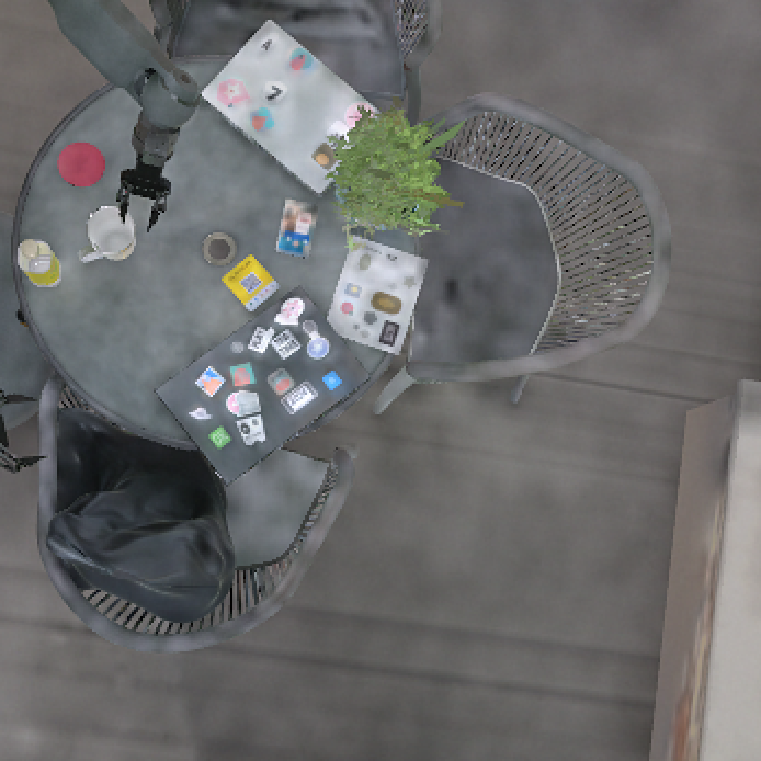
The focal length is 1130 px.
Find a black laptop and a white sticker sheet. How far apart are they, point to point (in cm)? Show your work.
Black laptop: pixel (297, 373), depth ≈ 226.7 cm
White sticker sheet: pixel (378, 310), depth ≈ 232.8 cm
Difference across the image ≈ 21.1 cm
Depth difference = 232.8 - 226.7 = 6.1 cm
Straight-line distance = √(difference across the image² + depth difference²) = √(21.1² + 6.1²) = 22.0 cm
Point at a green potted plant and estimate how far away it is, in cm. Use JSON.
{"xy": [382, 163], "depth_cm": 217.3}
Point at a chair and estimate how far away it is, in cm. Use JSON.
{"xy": [514, 251], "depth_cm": 270.8}
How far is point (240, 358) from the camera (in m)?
2.257
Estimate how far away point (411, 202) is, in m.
2.161
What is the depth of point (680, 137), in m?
3.243
